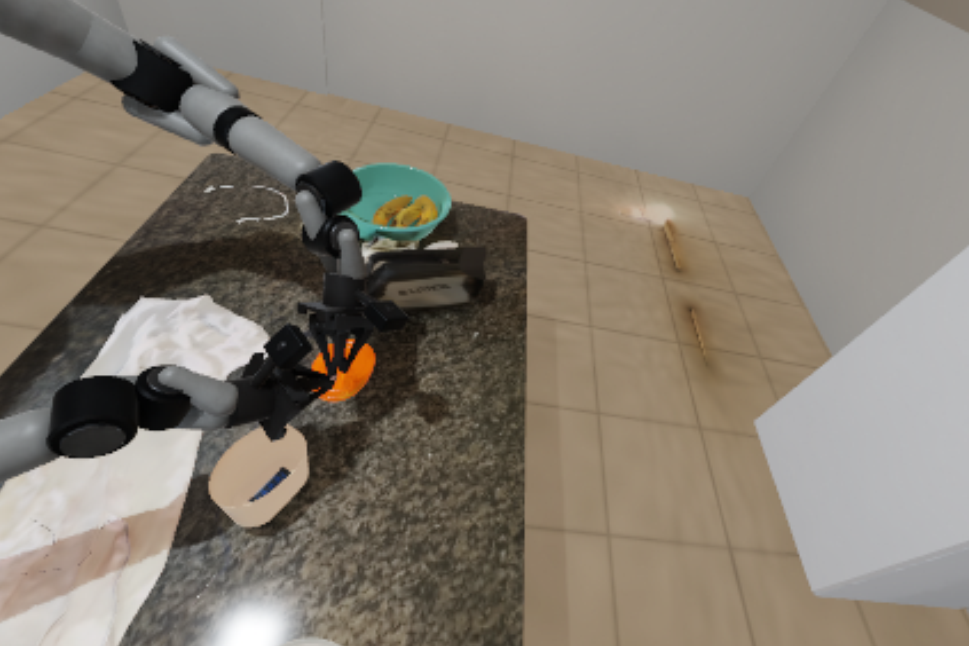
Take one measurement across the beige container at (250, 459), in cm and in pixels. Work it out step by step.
Actual size ≈ 11.0 cm
Opposite edges: (235, 444), (289, 499)
Size in the image = sqrt((289 - 235)^2 + (499 - 444)^2) = 77 px
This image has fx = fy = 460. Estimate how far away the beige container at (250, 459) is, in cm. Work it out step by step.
Distance from the camera = focal length * actual size / size in the image = 460 * 11.0 / 77 = 65.7 cm
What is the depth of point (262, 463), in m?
0.69
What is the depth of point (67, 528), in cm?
59.7
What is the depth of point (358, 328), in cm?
66.3
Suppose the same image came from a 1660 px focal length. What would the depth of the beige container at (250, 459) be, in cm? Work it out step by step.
Distance from the camera = focal length * actual size / size in the image = 1660 * 11.0 / 77 = 237.1 cm
